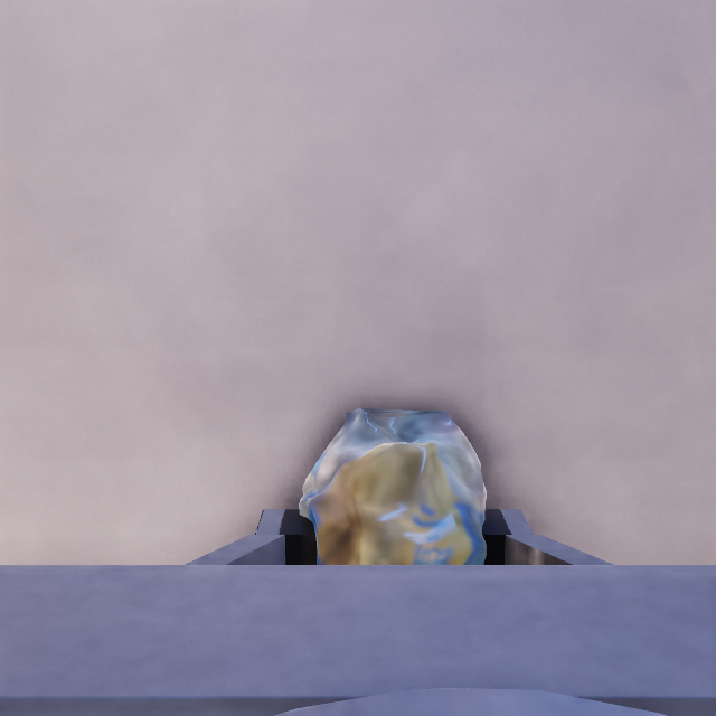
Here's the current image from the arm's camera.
The real-world distance between the spot at (145, 412) and the spot at (464, 681) is approximately 11.6 cm.
Between the spot at (620, 477) and the spot at (464, 681), the object deeper in the scene is the spot at (620, 477).
The depth at the spot at (313, 679) is 9.8 cm.
From the viewpoint of this photo, the spot at (195, 148) is 17.8 cm away.
The estimated depth of the spot at (573, 181) from the camera is 17.9 cm.
